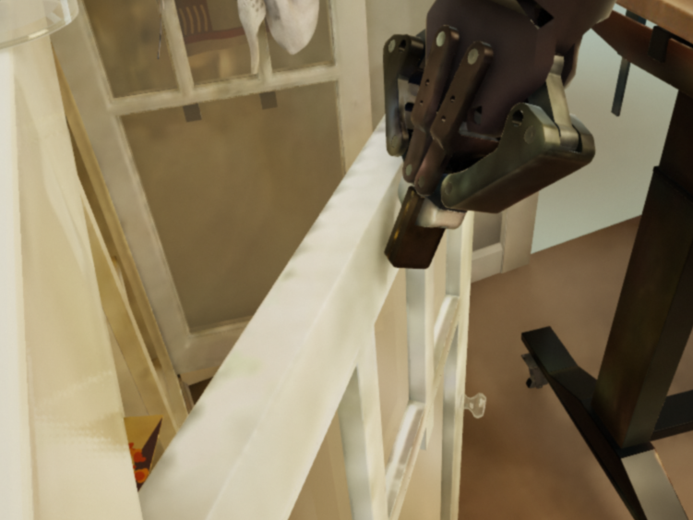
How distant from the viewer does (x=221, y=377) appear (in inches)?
8.53

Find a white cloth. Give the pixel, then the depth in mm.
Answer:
(292, 34), 956 mm

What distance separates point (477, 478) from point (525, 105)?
3.814 feet

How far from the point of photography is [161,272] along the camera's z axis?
1241 millimetres

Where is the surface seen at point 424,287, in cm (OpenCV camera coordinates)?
(5.3, 1.9, 42.9)

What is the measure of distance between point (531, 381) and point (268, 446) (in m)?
1.308

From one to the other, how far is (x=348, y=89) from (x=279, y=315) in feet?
3.000

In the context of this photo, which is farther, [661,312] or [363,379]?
[661,312]

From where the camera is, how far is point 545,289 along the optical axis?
1.680 meters

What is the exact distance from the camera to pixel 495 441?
1.331 meters

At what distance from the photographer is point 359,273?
27.8cm

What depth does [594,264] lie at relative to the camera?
5.721 ft

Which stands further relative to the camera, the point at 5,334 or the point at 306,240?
the point at 306,240

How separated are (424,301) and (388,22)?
0.919 metres

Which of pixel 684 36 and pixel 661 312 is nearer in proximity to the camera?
pixel 684 36

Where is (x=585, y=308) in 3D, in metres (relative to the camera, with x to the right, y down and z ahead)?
(0.602, 0.121, 1.616)

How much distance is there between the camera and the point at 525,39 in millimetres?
233

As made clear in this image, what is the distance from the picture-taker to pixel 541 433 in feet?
4.386
